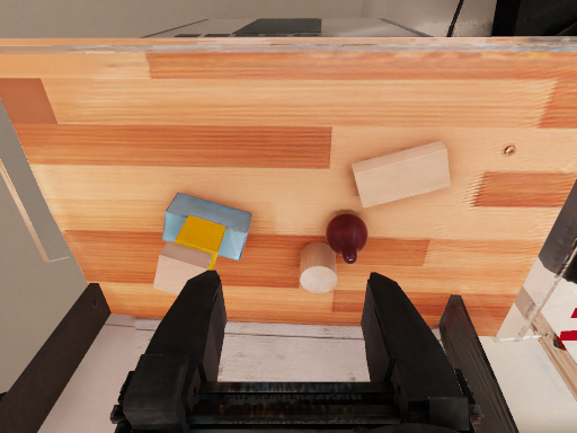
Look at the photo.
1. How far would my fingertips travel in a straight line to get to the rectangular building block at x=229, y=242?
A) 6.8 cm
B) 12.9 cm
B
2. does the gripper's pointing line pass within 3 cm of the light wooden block at x=371, y=182
A) Yes
B) No
B
3. If you want to line up with the yellow block at x=201, y=236, is it a left or a right move?
A) left
B) right
A
4. What distance along the pointing axis separates the jaws from the spot at x=574, y=77?
A) 29.4 cm
B) 19.1 cm
C) 12.4 cm
C
